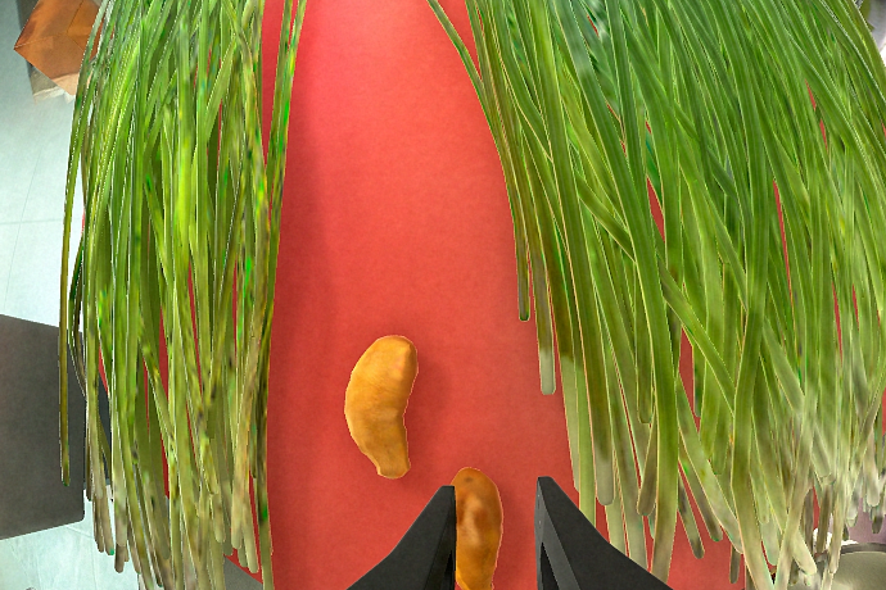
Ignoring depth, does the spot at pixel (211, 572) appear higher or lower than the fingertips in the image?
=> lower
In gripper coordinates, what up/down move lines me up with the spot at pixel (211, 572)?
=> down 6.2 centimeters
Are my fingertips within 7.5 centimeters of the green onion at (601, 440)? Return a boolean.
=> true
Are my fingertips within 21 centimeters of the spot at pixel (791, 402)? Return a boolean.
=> true
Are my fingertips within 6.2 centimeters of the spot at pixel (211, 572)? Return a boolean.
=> false
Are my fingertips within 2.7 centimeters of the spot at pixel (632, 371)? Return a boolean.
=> false
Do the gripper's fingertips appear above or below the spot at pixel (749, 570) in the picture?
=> above
